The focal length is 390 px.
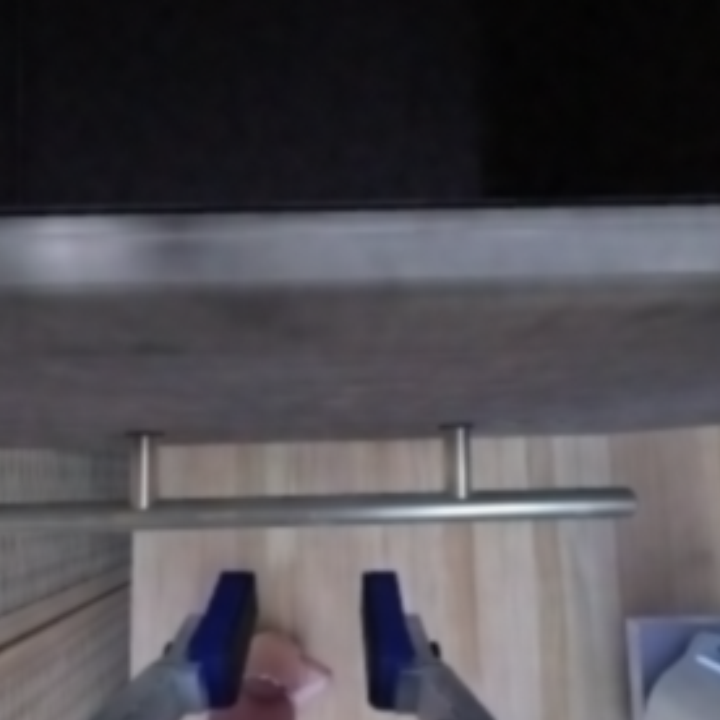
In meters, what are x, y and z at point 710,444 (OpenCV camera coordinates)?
(0.409, 0.123, 0.483)

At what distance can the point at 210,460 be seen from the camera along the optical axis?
428 millimetres

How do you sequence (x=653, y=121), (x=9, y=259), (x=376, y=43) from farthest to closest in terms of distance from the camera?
(x=376, y=43) → (x=653, y=121) → (x=9, y=259)

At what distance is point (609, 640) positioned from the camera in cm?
40.0

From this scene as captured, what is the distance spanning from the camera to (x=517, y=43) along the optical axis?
0.286 metres

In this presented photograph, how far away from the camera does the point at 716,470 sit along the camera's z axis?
474mm

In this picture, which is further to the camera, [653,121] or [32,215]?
[653,121]

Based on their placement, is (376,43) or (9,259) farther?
(376,43)

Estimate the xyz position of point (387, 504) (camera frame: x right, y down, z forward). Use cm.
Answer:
(0.7, 4.7, 10.9)

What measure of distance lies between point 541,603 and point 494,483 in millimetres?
145

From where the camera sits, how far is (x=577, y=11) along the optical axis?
0.293 m

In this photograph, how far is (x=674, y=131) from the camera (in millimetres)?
207

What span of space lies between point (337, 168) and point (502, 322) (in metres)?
0.245

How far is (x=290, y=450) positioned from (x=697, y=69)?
397 mm

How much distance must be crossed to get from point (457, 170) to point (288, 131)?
0.100 m

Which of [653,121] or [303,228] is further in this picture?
[653,121]

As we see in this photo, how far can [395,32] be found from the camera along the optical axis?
281 millimetres

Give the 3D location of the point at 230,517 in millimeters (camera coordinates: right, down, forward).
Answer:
(-39, 50, 104)

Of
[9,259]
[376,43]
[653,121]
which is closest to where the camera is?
[9,259]

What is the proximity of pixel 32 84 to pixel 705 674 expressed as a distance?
714mm

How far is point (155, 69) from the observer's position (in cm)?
26.1

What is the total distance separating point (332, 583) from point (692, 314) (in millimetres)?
457

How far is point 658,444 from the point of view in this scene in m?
0.478
